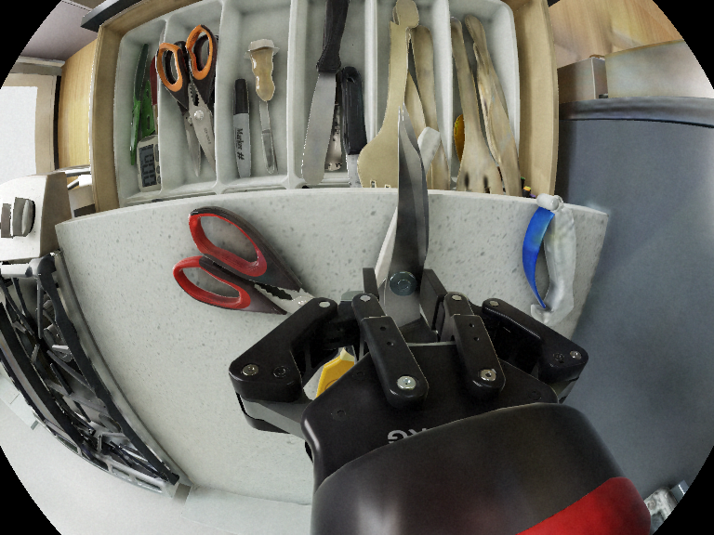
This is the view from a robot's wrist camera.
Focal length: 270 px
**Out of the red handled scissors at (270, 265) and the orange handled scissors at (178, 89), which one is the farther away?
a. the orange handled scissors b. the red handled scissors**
a

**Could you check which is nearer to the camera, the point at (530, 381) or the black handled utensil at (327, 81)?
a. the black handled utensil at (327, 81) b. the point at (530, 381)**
b

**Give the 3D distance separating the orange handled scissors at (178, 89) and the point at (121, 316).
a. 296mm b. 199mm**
a

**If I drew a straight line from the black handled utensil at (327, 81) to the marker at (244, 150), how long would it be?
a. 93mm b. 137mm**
b

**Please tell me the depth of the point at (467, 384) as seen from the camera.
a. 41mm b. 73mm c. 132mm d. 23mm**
b

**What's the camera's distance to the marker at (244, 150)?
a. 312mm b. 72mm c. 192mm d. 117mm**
a

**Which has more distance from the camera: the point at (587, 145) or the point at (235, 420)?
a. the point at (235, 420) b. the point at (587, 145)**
a

